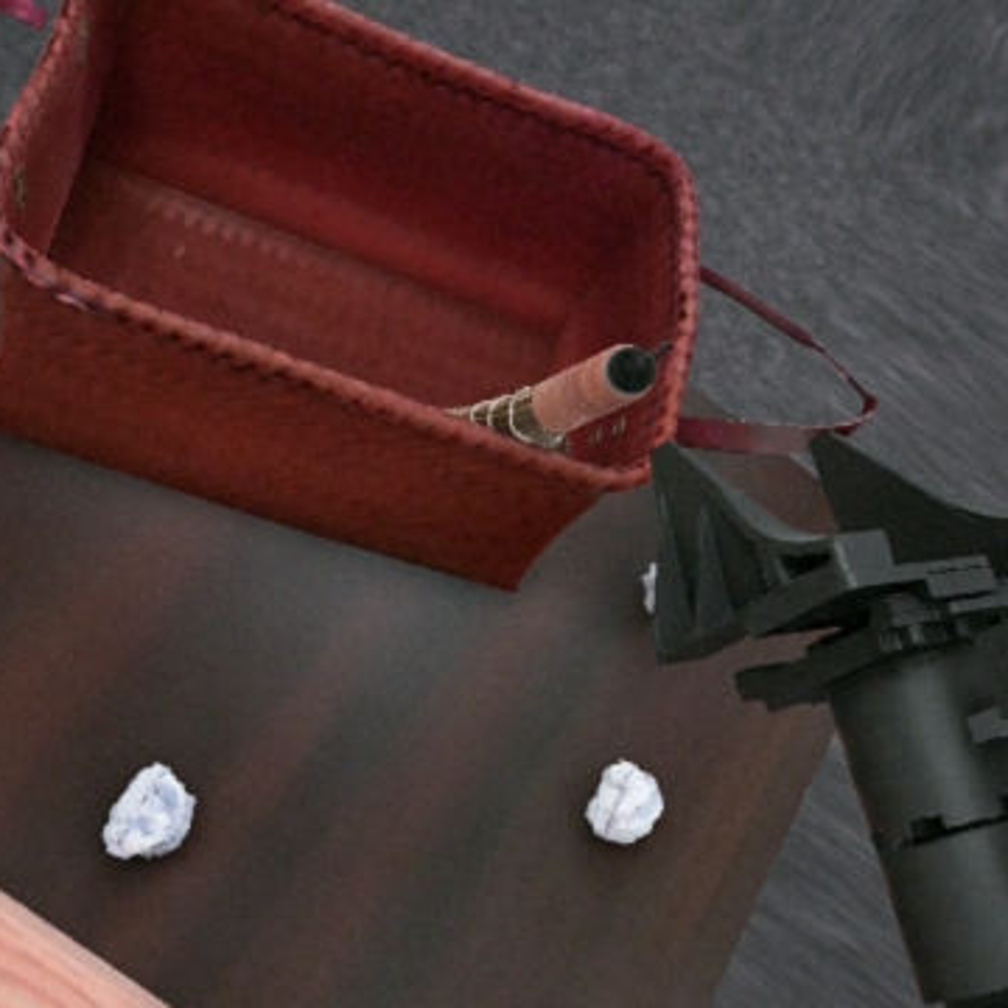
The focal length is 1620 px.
Camera-wise, the white crumpled paper ball at pixel 149,833 or the red storage basket at pixel 239,161, which is closer?
=> white crumpled paper ball
Am I right that the white crumpled paper ball at pixel 149,833 is wider than 8 centimetres? Reply YES or NO.
=> NO
For this image, determine the depth of the broom. In centimetres, please. Digits only.
=> 75.3
